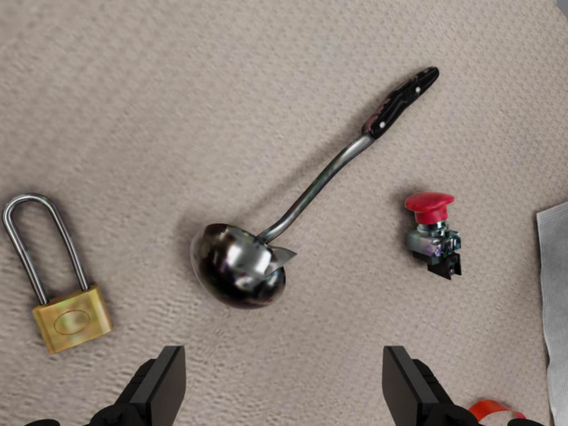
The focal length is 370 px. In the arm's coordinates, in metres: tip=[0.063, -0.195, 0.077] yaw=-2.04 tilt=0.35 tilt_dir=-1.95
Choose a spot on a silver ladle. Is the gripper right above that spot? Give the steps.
Silver ladle: at (250, 261)
Spot straight below the gripper: (235, 290)
Offset right in the picture ≈ 0.008 m
Offset up in the picture ≈ 0.021 m
Picture right, in the arm's axes = (cos(yaw), sin(yaw)) = (cos(-2.04), sin(-2.04)) = (-0.452, -0.892)
Picture up, in the arm's axes = (-sin(yaw), cos(yaw)) = (0.892, -0.452)
Move = offset right · picture right + offset up · picture up = 0.008 · (-0.452, -0.892) + 0.021 · (0.892, -0.452) = (0.015, -0.017) m
Target = tip + move = (0.063, -0.195) + (0.015, -0.017) = (0.078, -0.212) m
Length of the move = √(0.015² + (-0.017)²) = 0.023 m
Lined up (within 0.02 m)? 0.023 ≥ 0.02, so no
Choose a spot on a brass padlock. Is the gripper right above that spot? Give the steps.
Brass padlock: at (78, 310)
Spot straight below the gripper: (235, 290)
Offset right in the picture ≈ -0.096 m
Offset up in the picture ≈ -0.009 m
Picture right, in the arm's axes = (cos(yaw), sin(yaw)) = (cos(-2.04), sin(-2.04)) = (-0.452, -0.892)
Picture up, in the arm's axes = (-sin(yaw), cos(yaw)) = (0.892, -0.452)
Move = offset right · picture right + offset up · picture up = -0.096 · (-0.452, -0.892) + (-0.009) · (0.892, -0.452) = (0.035, 0.090) m
Target = tip + move = (0.063, -0.195) + (0.035, 0.090) = (0.098, -0.105) m
Length of the move = √(0.035² + 0.090²) = 0.097 m
Lined up (within 0.02 m)? 0.097 ≥ 0.02, so no
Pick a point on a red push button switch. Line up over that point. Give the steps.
Red push button switch: at (441, 248)
Spot straight below the gripper: (235, 290)
Offset right in the picture ≈ 0.177 m
Offset up in the picture ≈ 0.014 m
Picture right, in the arm's axes = (cos(yaw), sin(yaw)) = (cos(-2.04), sin(-2.04)) = (-0.452, -0.892)
Picture up, in the arm's axes = (-sin(yaw), cos(yaw)) = (0.892, -0.452)
Move = offset right · picture right + offset up · picture up = 0.177 · (-0.452, -0.892) + 0.014 · (0.892, -0.452) = (-0.068, -0.164) m
Target = tip + move = (0.063, -0.195) + (-0.068, -0.164) = (-0.005, -0.359) m
Length of the move = √((-0.068)² + (-0.164)²) = 0.178 m
Already lined up (within 0.02 m)? 0.178 ≥ 0.02, so no
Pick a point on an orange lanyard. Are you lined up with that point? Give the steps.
Orange lanyard: at (484, 405)
Spot straight below the gripper: (235, 290)
Offset right in the picture ≈ 0.264 m
Offset up in the picture ≈ -0.163 m
Picture right, in the arm's axes = (cos(yaw), sin(yaw)) = (cos(-2.04), sin(-2.04)) = (-0.452, -0.892)
Picture up, in the arm's axes = (-sin(yaw), cos(yaw)) = (0.892, -0.452)
Move = offset right · picture right + offset up · picture up = 0.264 · (-0.452, -0.892) + (-0.163) · (0.892, -0.452) = (-0.265, -0.162) m
Target = tip + move = (0.063, -0.195) + (-0.265, -0.162) = (-0.202, -0.357) m
Length of the move = √((-0.265)² + (-0.162)²) = 0.311 m
Lined up (within 0.02 m)? 0.311 ≥ 0.02, so no
